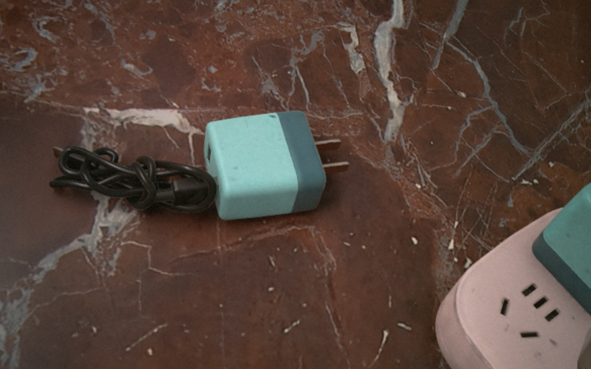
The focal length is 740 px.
(1) Report the point-to-point distance between the bundled black cable seen at (149, 184) and the point at (195, 148). (in meters)
Solution: 0.045 m
(2) Tell me the distance between the camera and the bundled black cable seen at (149, 184). (in meters)
Solution: 0.301 m
(3) How far is the blue plug seen at (261, 174) from where the picture was taken (meters)?
Solution: 0.306 m
